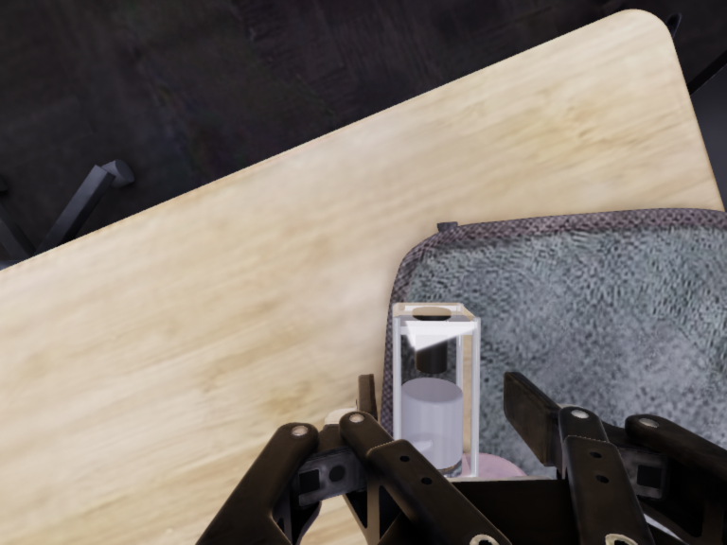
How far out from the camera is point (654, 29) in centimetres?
16.8

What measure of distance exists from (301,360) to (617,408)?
172 mm

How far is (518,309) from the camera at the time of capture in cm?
17.7

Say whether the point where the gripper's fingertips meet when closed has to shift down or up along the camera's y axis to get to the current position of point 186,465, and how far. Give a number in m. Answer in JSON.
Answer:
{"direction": "down", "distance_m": 0.053}

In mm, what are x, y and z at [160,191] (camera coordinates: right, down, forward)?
(-545, -217, 906)

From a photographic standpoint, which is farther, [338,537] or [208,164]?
[208,164]

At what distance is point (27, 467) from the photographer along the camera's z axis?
18.9cm

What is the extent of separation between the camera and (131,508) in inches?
7.53

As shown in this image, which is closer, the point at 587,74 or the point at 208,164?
the point at 587,74

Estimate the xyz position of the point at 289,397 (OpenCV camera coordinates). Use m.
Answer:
(-0.041, 0.069, 0.185)

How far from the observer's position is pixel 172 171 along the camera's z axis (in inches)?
35.48

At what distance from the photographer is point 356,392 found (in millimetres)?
185

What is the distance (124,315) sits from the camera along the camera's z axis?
18.2cm

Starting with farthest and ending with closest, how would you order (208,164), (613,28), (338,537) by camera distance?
(208,164), (338,537), (613,28)

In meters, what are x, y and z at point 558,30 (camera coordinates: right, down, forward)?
(0.502, -0.621, 0.867)

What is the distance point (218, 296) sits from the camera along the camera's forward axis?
0.181 meters

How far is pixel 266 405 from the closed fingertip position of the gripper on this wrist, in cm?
9.3

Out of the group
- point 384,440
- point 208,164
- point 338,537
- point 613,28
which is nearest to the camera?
point 384,440

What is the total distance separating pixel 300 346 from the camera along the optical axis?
0.183 meters

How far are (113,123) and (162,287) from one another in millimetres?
986

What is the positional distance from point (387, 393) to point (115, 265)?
161 millimetres

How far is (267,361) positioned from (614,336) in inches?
7.29

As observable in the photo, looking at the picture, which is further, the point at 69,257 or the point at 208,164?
the point at 208,164

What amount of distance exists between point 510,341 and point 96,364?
22.4 cm

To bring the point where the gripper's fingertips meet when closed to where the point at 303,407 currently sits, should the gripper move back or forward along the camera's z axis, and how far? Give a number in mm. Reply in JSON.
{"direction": "forward", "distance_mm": 23}

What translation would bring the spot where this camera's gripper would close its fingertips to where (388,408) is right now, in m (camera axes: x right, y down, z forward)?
(-0.022, 0.018, 0.019)

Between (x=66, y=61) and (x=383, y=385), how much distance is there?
1.212 m
